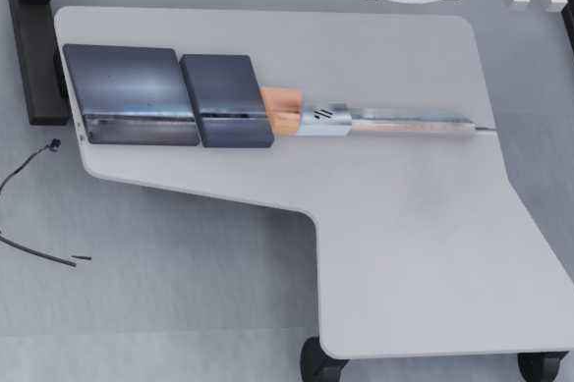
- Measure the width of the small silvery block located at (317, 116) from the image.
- 0.2 feet
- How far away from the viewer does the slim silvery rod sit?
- 14.8 feet
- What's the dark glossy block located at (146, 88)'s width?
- 0.7 feet
